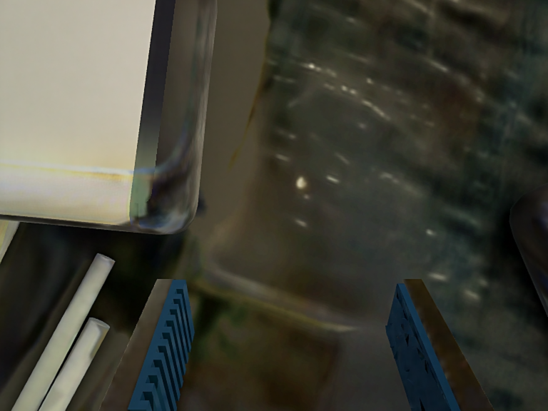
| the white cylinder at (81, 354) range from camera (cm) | 26.0 |
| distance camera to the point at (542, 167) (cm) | 29.8 |
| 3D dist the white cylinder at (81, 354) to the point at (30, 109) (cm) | 17.7 |
